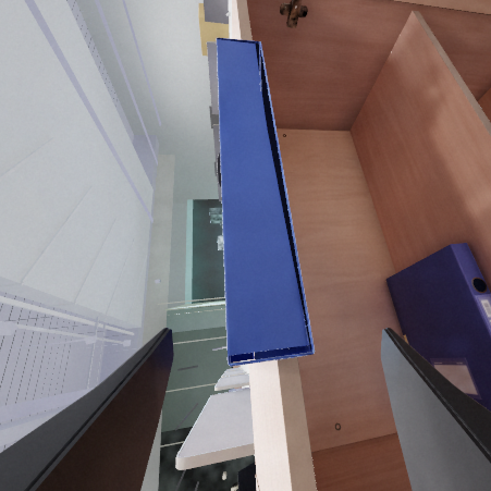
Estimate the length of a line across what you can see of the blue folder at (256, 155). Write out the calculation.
Physical span ≈ 27.0 cm
Edge pixels: (248, 40), (271, 360)
Span in pixels = √((271 - 248)² + (360 - 40)²) = 321 px
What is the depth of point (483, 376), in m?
0.436
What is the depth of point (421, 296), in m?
0.568
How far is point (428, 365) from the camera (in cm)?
7.2
